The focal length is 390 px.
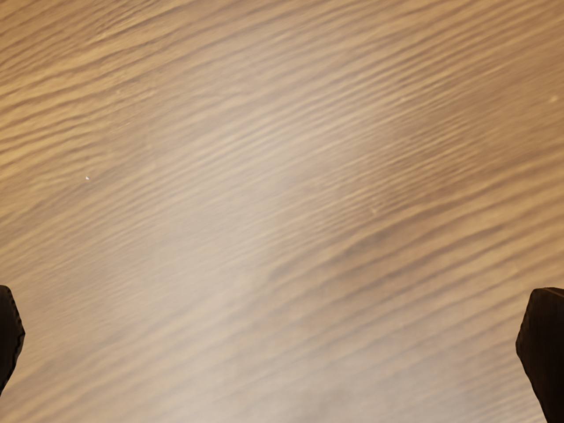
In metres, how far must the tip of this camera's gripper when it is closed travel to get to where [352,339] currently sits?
0.17

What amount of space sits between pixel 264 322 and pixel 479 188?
143 millimetres

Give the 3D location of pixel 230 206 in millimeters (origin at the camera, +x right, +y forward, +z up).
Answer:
(-30, 226, 3)

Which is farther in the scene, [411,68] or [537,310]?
[411,68]

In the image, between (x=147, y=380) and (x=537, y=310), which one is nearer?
(x=537, y=310)

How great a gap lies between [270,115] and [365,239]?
0.292 ft

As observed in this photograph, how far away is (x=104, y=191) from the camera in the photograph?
230 millimetres

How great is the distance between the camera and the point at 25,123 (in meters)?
0.23

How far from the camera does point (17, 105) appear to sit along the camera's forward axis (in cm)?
23.3

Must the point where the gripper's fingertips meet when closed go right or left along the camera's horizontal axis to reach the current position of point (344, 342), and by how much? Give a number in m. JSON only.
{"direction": "right", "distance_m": 0.038}

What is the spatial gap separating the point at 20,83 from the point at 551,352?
278 mm

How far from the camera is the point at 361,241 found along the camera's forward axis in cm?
22.2

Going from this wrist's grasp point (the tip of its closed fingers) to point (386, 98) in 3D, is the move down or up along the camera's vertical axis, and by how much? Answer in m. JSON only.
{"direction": "up", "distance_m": 0.083}

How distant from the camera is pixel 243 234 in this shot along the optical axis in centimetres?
22.6

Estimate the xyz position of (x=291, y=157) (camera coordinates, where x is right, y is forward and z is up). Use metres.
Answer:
(0.005, 0.224, 0.031)

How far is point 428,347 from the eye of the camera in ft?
0.72

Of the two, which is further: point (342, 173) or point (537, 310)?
point (342, 173)

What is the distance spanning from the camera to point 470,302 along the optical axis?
0.22 meters

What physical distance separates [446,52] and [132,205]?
0.648 feet

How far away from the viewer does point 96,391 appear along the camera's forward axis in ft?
0.76

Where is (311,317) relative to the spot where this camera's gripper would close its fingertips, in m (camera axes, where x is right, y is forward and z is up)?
(0.019, 0.151, -0.040)

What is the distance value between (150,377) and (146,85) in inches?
6.70

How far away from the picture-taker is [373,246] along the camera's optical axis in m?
0.22

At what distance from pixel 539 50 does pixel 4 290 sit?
26.1 centimetres

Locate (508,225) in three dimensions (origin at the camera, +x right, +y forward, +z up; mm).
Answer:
(125, 218, -8)
